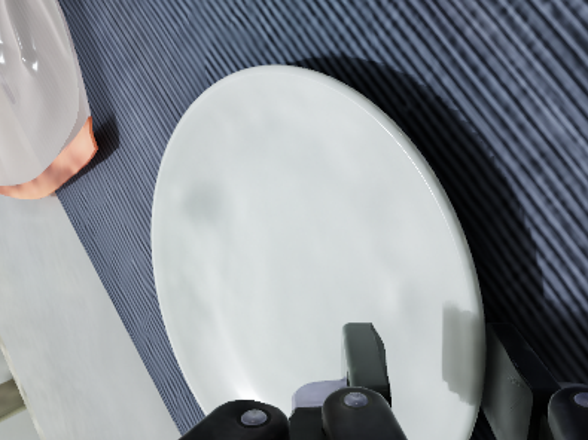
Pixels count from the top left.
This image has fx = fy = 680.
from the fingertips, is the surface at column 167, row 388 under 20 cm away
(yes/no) yes
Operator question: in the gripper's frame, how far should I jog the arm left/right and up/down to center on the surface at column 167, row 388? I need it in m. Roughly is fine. 0.09 m to the left and 0.07 m down
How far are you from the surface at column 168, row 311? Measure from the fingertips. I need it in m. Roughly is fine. roughly 0.12 m
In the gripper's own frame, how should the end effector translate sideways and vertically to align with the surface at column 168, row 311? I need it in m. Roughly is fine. 0.08 m to the left and 0.02 m down
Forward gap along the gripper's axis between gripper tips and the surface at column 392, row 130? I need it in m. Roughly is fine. roughly 0.01 m
